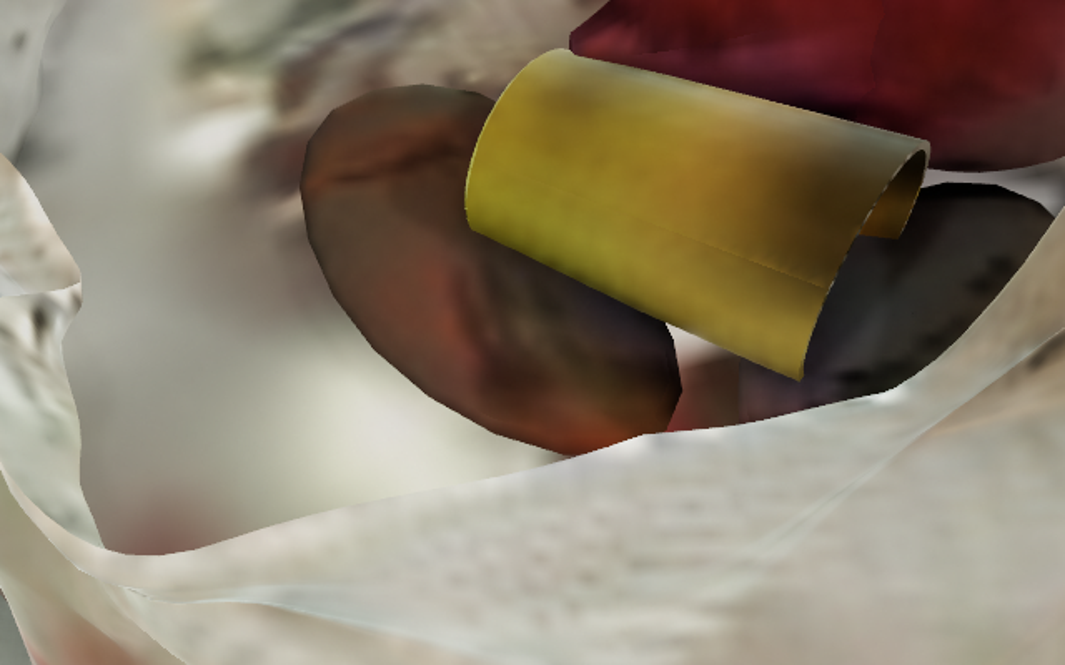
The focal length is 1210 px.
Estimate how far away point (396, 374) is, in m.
0.225
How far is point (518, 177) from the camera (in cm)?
20.9
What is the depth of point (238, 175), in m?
0.257
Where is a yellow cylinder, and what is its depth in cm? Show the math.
Pixel: (706, 226)
Opposite edges: (637, 309), (730, 91)
Size in pixels = sqrt((730 - 637)**2 + (309 - 91)**2) = 237 px
Real size ~ 4.0 cm
Distance = focal length * real size / size in pixels = 1210 * 4.0 / 237 = 20.4 cm
